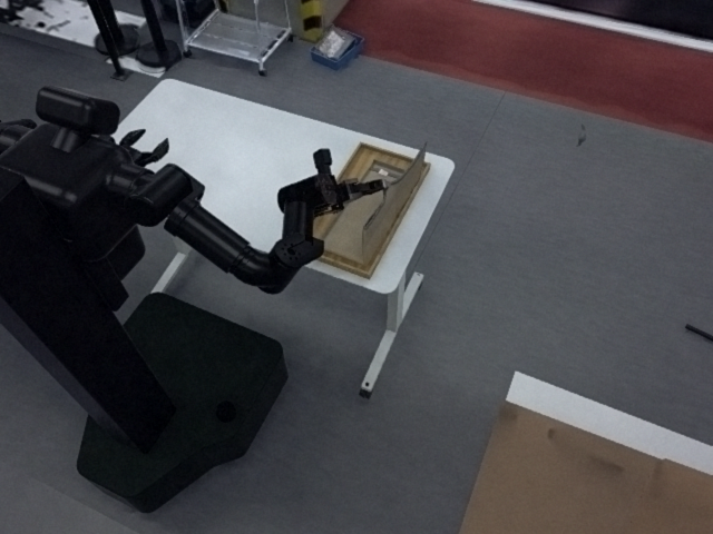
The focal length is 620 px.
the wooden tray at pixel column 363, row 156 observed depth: 2.11 m.
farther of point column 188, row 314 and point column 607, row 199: Point column 607, row 199.
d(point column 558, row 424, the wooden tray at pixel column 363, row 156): 1.26 m.
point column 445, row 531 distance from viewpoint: 2.14 m.
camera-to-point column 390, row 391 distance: 2.46 m.
